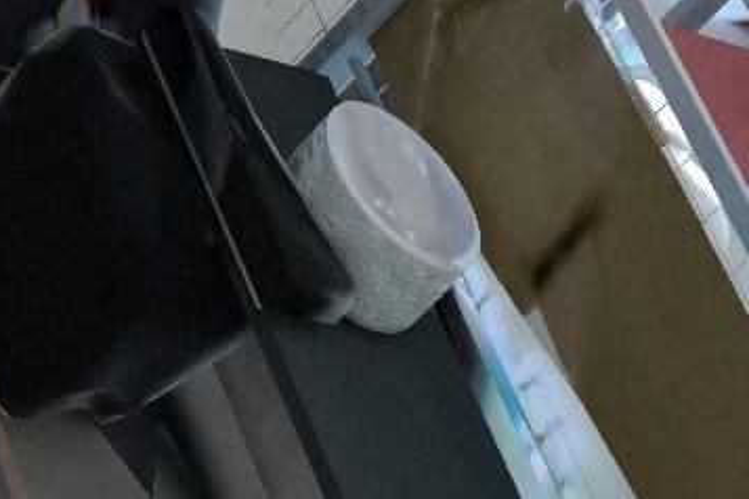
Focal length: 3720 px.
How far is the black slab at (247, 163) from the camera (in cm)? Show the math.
Physical size ≈ 9.5 cm
Edge pixels: (205, 187), (274, 148)
Size in pixels = √((274 - 205)² + (187 - 148)²) = 79 px
Distance from the camera = focal length · physical size / size in pixels = 3720 · 9.5 / 79 = 447.3 cm
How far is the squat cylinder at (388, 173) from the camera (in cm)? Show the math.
Physical size ≈ 24.8 cm
Edge pixels: (333, 106), (468, 268)
Size in pixels = √((468 - 333)² + (268 - 106)²) = 211 px
Distance from the camera = focal length · physical size / size in pixels = 3720 · 24.8 / 211 = 437.2 cm
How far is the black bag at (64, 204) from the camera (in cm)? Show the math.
Physical size ≈ 43.0 cm
Edge pixels: (12, 69), (143, 404)
Size in pixels = √((143 - 12)² + (404 - 69)²) = 360 px
Distance from the camera = focal length · physical size / size in pixels = 3720 · 43.0 / 360 = 444.3 cm
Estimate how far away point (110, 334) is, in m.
4.293
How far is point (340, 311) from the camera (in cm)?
427.6
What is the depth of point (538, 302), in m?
4.374
